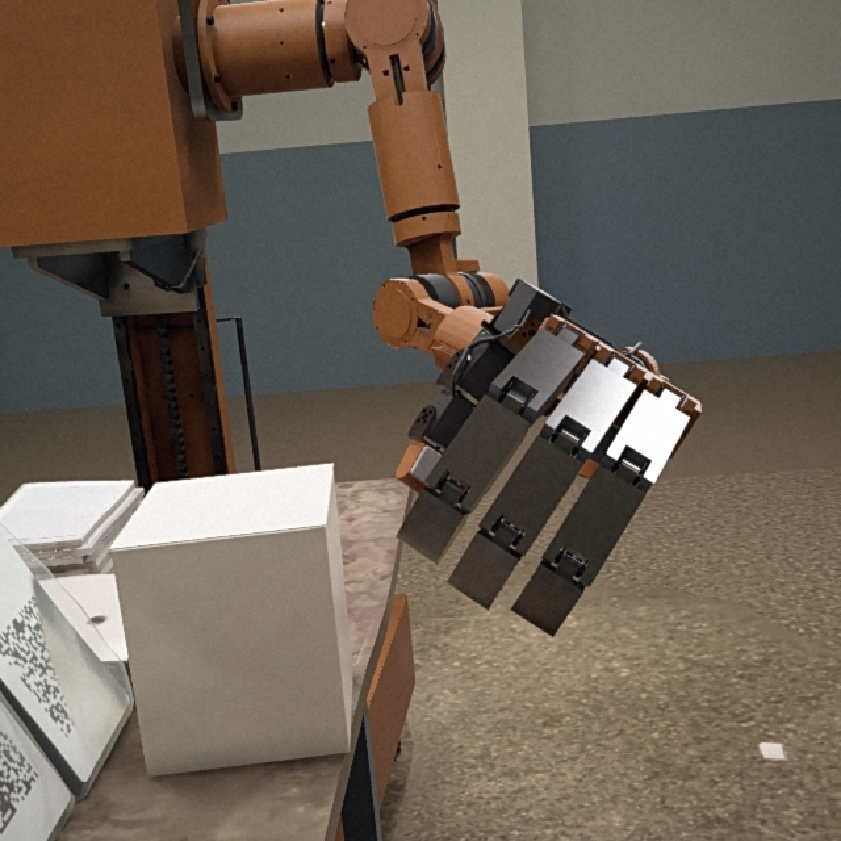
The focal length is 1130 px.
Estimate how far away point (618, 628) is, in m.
2.332
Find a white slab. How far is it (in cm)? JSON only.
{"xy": [88, 505], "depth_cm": 97.9}
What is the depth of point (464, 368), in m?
0.813
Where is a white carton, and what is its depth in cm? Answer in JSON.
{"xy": [226, 563], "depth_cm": 63.2}
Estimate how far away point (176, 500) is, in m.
0.699
